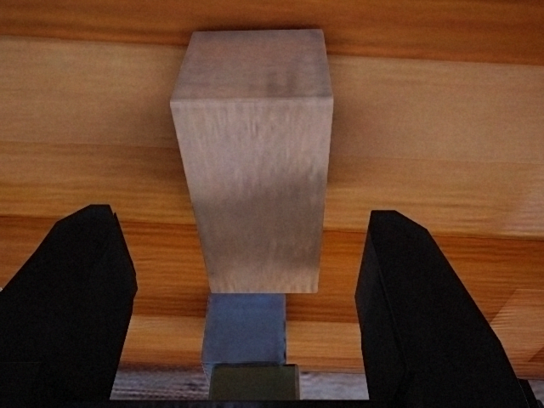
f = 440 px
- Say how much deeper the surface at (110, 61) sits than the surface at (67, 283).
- approximately 1.1 in
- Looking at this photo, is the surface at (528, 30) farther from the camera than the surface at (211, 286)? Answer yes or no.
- no
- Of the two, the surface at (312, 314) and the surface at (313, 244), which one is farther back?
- the surface at (312, 314)
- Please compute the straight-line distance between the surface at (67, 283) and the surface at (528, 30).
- approximately 4.3 in
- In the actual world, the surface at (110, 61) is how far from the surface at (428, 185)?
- approximately 3.7 in
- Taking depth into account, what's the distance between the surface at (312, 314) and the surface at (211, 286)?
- approximately 3.1 in
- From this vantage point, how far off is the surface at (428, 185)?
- approximately 5.2 in
